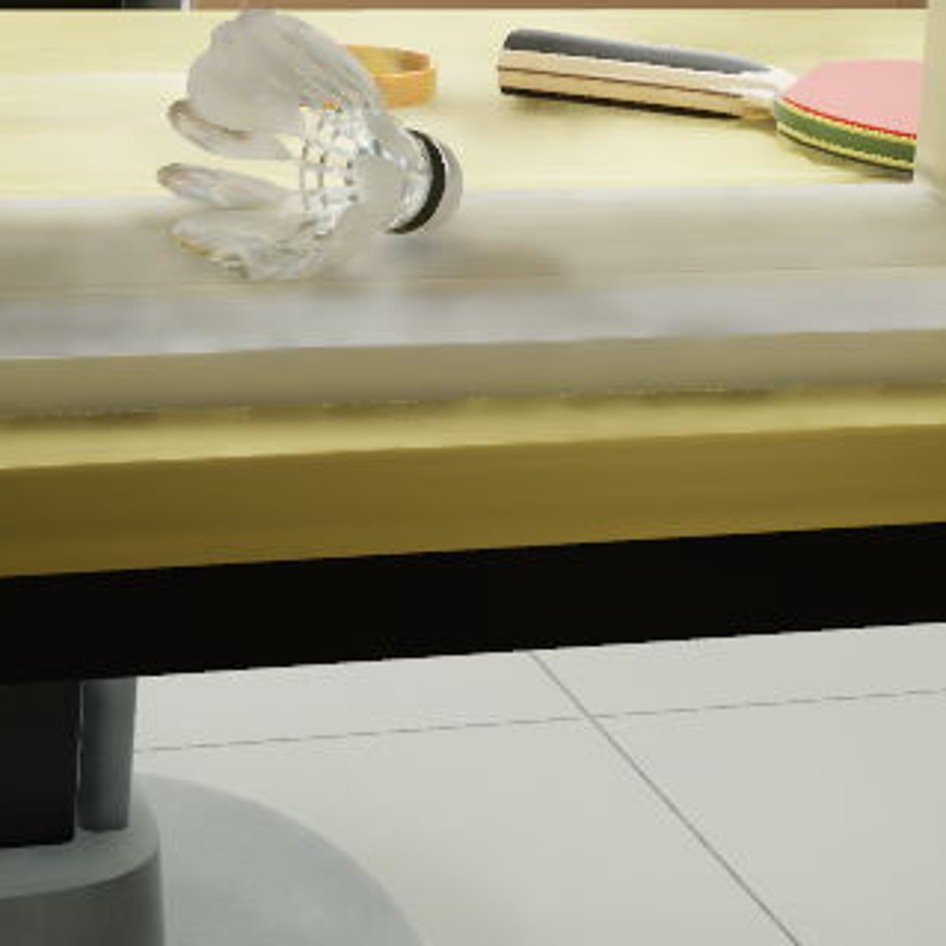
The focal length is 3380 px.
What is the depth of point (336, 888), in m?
1.686
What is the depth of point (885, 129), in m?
1.066
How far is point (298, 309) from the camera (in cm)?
79.7
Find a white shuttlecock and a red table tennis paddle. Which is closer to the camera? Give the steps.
White shuttlecock: pixel (407, 170), depth ~ 85.0 cm
Red table tennis paddle: pixel (867, 90), depth ~ 113.0 cm
Comparison: 85.0 < 113.0
Closer to the camera: white shuttlecock
